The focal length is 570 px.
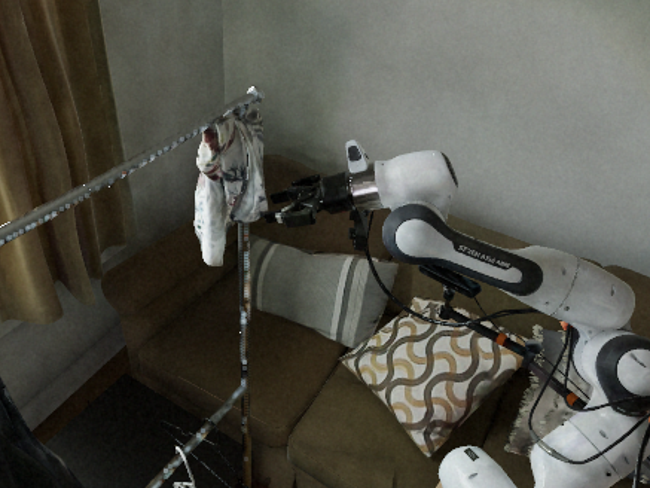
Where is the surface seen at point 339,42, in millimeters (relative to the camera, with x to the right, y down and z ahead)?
(58, -823, 2339)

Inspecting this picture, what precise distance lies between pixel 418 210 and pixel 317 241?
139.2cm

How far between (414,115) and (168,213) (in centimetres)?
119.1

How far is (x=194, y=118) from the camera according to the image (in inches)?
101.13

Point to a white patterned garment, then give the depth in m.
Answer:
[225, 148], 0.999 m

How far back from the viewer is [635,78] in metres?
1.966

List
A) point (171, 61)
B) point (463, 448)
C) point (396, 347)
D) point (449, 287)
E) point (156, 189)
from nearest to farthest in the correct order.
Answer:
point (463, 448) → point (449, 287) → point (396, 347) → point (171, 61) → point (156, 189)

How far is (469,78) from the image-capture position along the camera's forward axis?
2.194 m

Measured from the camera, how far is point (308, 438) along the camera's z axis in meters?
1.867

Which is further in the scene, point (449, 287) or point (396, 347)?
point (396, 347)

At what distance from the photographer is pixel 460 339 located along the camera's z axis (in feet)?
6.515

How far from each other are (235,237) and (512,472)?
1318 millimetres

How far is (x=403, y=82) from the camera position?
2312 mm

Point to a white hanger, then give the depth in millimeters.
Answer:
(177, 484), 1479 millimeters

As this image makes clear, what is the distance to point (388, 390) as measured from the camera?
193.5 centimetres

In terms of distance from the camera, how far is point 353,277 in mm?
2223

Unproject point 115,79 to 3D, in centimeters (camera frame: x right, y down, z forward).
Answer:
(-77.5, -60.8, 204.0)

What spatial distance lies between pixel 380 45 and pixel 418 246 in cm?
154.2

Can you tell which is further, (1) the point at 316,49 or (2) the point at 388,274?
(1) the point at 316,49
